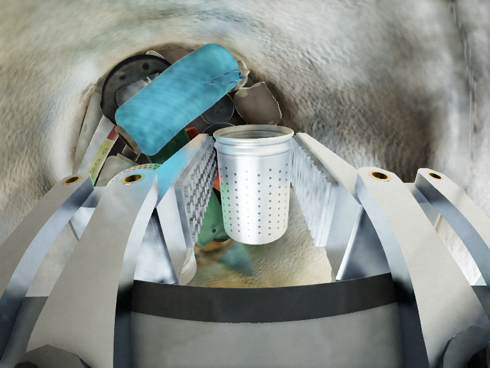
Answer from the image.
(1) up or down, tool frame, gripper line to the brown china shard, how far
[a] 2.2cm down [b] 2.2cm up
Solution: [b]
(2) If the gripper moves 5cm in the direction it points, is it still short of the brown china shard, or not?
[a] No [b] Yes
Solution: [a]
